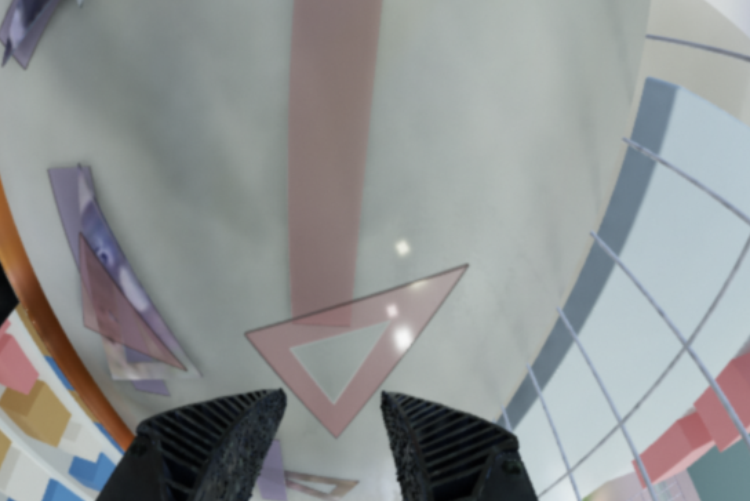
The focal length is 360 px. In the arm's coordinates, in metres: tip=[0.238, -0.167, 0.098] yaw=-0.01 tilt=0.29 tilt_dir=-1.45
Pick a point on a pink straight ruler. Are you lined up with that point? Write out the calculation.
Pink straight ruler: at (338, 58)
Where the gripper would land: (336, 296)
Error right in the image ~ 0.005 m
Error up in the image ~ 0.099 m
Image right, in the arm's axes = (cos(yaw), sin(yaw)) = (cos(-0.01), sin(-0.01)) = (1.000, -0.010)
Image up, in the arm's axes = (-sin(yaw), cos(yaw)) = (0.010, 1.000)
Move = error right * image right + error up * image up = 0.005 * (1.000, -0.010) + 0.099 * (0.010, 1.000) = (0.006, 0.099) m
New position = tip + move = (0.238, -0.167) + (0.006, 0.099) = (0.244, -0.068) m
Length of the move = sqrt(0.006**2 + 0.099**2) = 0.099 m
Lined up (within 0.02 m)? 0.099 >= 0.02, so no
